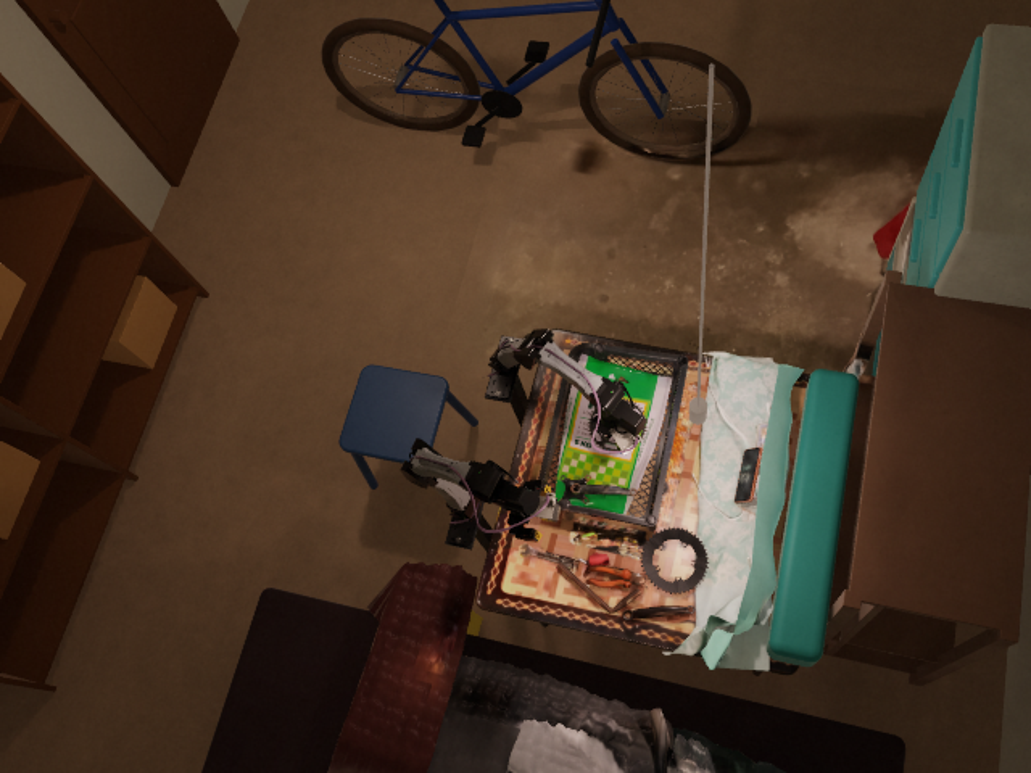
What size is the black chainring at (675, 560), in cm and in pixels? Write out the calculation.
Actual span: about 17.1 cm
Opposite edges: (652, 537), (697, 582)
Span in pixels = sqrt((697 - 652)^2 + (582 - 537)^2) = 64 px
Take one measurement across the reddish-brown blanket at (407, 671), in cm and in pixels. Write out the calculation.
Actual span: about 26.9 cm
Opposite edges: (365, 662), (452, 682)
Span in pixels = sqrt((452 - 365)^2 + (682 - 662)^2) = 89 px
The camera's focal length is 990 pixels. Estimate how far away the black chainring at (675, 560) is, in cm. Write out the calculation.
Depth = focal length * actual span / span in pixels = 990 * 17.1 / 64 = 264.5 cm
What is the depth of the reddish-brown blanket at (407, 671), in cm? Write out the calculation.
Depth = focal length * actual span / span in pixels = 990 * 26.9 / 89 = 299.2 cm
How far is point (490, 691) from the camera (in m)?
2.828
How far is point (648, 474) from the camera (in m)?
2.829
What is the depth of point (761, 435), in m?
2.803
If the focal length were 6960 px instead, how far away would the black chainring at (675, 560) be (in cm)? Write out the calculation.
Depth = focal length * actual span / span in pixels = 6960 * 17.1 / 64 = 1859.6 cm
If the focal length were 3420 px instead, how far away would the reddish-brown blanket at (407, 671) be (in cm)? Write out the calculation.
Depth = focal length * actual span / span in pixels = 3420 * 26.9 / 89 = 1033.7 cm
